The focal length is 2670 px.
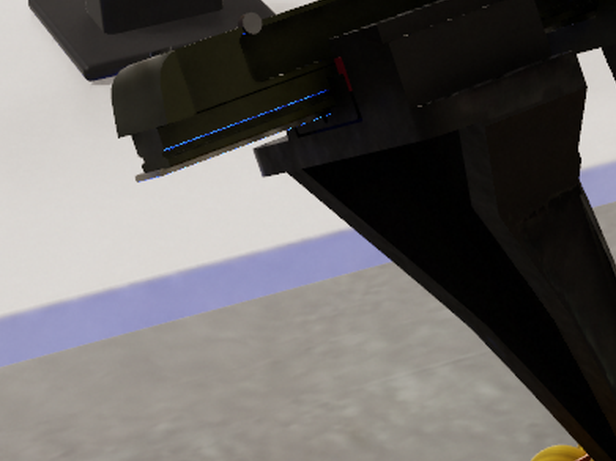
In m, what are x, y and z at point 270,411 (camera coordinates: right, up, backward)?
(-0.008, -0.039, -0.578)

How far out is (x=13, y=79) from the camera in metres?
0.744

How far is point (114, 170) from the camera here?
68.9 centimetres

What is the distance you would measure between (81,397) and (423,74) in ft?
0.688

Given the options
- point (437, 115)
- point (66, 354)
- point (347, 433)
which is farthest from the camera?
point (66, 354)

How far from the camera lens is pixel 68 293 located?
2.078 ft

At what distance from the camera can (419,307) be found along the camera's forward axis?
2.010ft

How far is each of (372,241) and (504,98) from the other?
0.188 ft

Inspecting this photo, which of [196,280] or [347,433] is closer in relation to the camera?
[347,433]

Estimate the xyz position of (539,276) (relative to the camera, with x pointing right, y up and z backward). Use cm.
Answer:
(3.7, -0.7, -42.2)

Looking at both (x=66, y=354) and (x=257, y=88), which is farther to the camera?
(x=66, y=354)

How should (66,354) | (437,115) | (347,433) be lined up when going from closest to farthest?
(437,115) → (347,433) → (66,354)

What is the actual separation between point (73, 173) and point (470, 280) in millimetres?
257

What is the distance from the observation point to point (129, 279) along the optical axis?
637 mm

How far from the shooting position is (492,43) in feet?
1.336

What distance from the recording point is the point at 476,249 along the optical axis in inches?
17.79

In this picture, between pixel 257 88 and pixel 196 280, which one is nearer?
pixel 257 88

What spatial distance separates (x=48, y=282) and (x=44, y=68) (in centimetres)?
12.5

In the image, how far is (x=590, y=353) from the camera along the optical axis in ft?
1.405

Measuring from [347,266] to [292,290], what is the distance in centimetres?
3.5

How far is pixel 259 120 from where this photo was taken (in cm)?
41.0

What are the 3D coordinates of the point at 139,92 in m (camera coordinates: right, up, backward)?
(-0.025, 0.021, -0.399)

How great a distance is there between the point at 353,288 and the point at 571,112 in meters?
0.218
